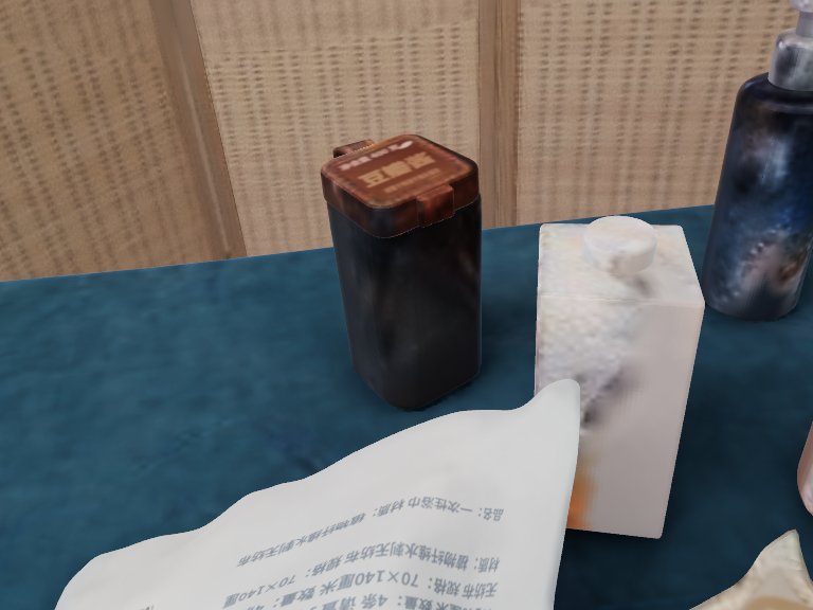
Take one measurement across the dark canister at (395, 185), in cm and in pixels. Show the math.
True span ≈ 6.8 cm
Edges: (324, 196), (478, 174)
Span in the image = √((478 - 324)² + (196 - 174)²) = 156 px
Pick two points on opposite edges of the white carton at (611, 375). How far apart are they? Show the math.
True span ≈ 5.3 cm
Edges: (534, 373), (691, 379)
Span in the image = √((691 - 534)² + (379 - 373)²) = 157 px
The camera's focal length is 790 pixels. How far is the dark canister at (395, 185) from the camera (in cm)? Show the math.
Distance from the camera = focal length × true span / span in the image = 790 × 6.8 / 156 = 34.4 cm
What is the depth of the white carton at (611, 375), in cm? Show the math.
Distance from the camera = focal length × true span / span in the image = 790 × 5.3 / 157 = 26.7 cm
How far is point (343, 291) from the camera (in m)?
0.38
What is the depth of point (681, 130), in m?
1.22
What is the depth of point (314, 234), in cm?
140.4
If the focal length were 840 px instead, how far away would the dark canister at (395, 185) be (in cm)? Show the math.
Distance from the camera = focal length × true span / span in the image = 840 × 6.8 / 156 = 36.6 cm
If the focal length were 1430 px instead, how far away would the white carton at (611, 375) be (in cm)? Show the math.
Distance from the camera = focal length × true span / span in the image = 1430 × 5.3 / 157 = 48.3 cm
